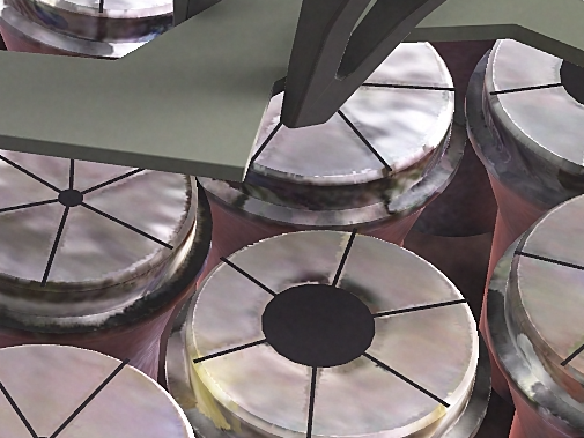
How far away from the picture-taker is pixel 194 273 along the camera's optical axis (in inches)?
30.60

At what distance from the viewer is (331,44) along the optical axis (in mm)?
724

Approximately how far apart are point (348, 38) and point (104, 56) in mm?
119

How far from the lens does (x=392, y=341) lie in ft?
2.46

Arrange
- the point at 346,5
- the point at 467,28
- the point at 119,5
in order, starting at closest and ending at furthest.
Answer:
the point at 346,5 → the point at 467,28 → the point at 119,5

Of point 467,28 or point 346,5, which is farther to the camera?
point 467,28

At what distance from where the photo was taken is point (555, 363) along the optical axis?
74.5 centimetres

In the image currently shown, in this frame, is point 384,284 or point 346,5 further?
point 384,284

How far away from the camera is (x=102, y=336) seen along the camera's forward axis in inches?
30.10

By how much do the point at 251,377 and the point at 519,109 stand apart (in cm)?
11.4

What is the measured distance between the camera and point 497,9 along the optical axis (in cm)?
76.5

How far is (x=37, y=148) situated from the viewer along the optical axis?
2.337 feet

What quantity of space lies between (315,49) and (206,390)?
0.265 feet

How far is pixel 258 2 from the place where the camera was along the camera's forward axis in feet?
2.47

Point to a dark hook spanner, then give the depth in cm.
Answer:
(209, 117), 72.3 cm

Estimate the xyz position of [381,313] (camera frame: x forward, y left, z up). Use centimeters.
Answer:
(75.7, -2.0, -2.2)

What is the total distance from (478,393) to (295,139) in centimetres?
8.4

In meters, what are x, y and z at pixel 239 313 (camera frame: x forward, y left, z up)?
(0.754, 0.012, -0.022)
